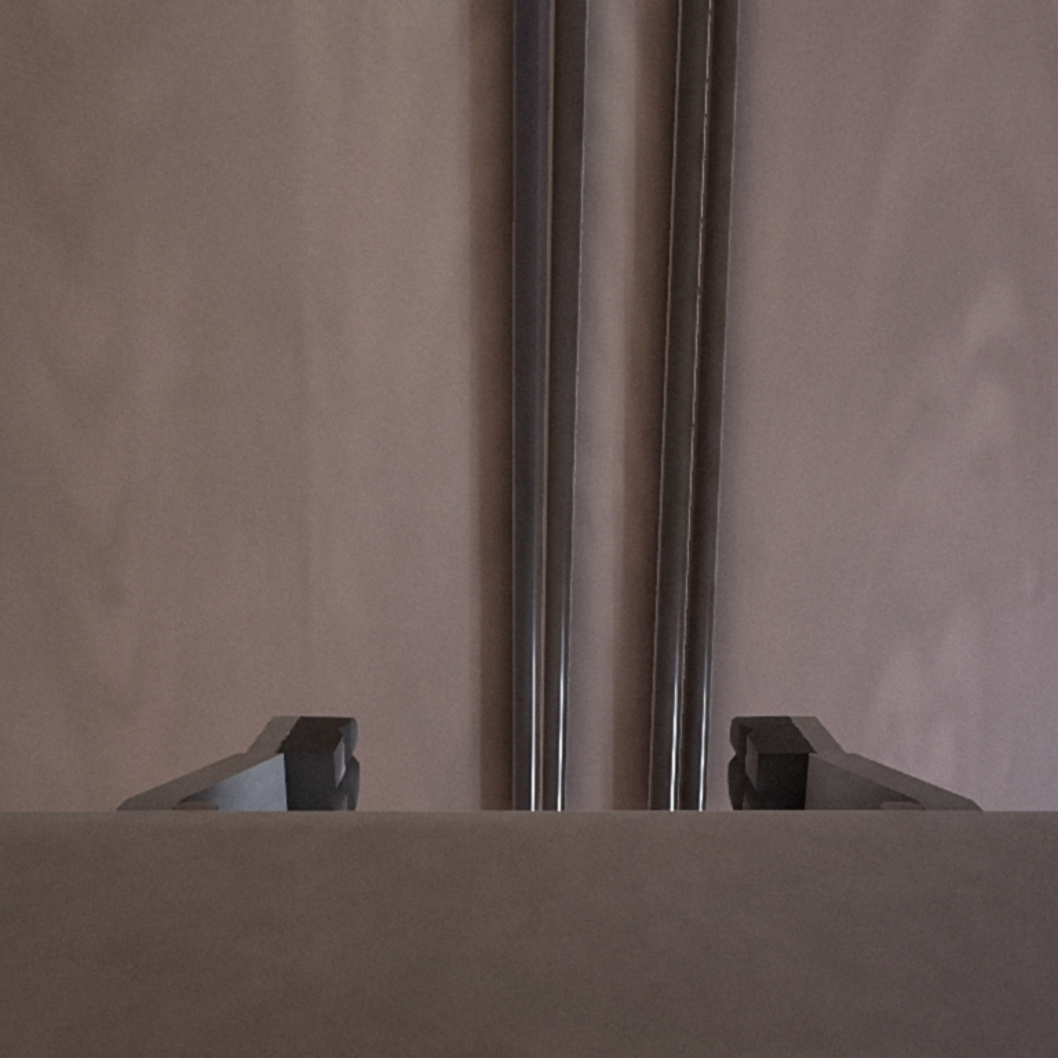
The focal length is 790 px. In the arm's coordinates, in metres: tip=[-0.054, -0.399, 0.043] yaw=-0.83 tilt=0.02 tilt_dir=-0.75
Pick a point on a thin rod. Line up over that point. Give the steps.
Thin rod: at (697, 76)
Going straight down, the gripper lands at: (532, 588)
Offset right in the picture ≈ 0.048 m
Offset up in the picture ≈ 0.155 m
Picture right, in the arm's axes = (cos(yaw), sin(yaw)) = (cos(-0.83), sin(-0.83)) = (0.675, -0.738)
Picture up, in the arm's axes = (-sin(yaw), cos(yaw)) = (0.738, 0.675)
Move = offset right * picture right + offset up * picture up = 0.048 * (0.675, -0.738) + 0.155 * (0.738, 0.675) = (0.147, 0.069) m
Target = tip + move = (-0.054, -0.399) + (0.147, 0.069) = (0.093, -0.330) m
Distance to move = sqrt(0.147^2 + 0.069^2) = 0.162 m
Lined up before moving (within 0.02 m)? 0.162 >= 0.02, so no
